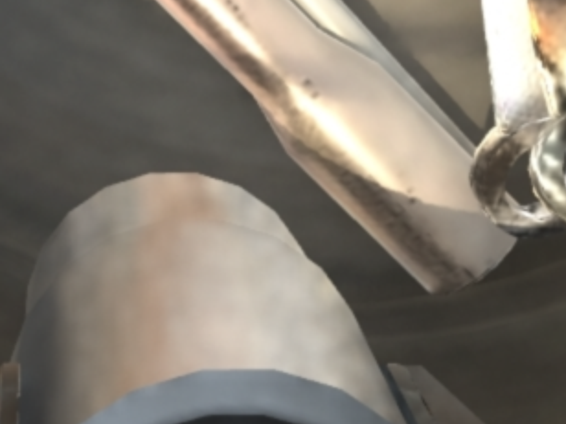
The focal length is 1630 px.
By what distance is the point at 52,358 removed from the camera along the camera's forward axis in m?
0.107

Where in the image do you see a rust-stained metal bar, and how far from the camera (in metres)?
(441,219), 0.300 metres

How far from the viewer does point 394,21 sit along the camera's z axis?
31.2 centimetres

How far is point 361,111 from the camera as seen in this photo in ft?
0.964

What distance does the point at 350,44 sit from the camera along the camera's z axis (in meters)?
0.302

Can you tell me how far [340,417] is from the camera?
0.097m

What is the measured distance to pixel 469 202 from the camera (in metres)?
0.301
